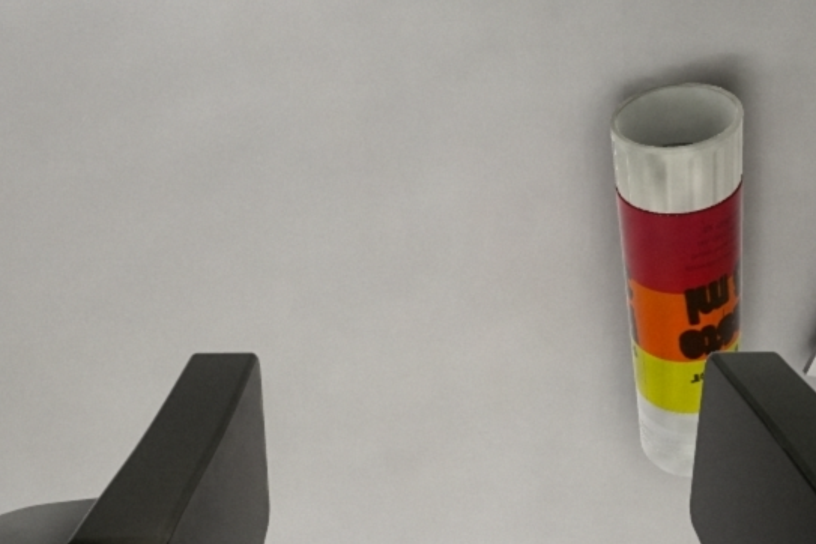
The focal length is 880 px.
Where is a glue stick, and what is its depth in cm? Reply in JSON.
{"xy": [666, 286], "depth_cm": 21.4}
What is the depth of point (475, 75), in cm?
20.7
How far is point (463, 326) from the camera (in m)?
0.258
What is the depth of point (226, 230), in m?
0.233
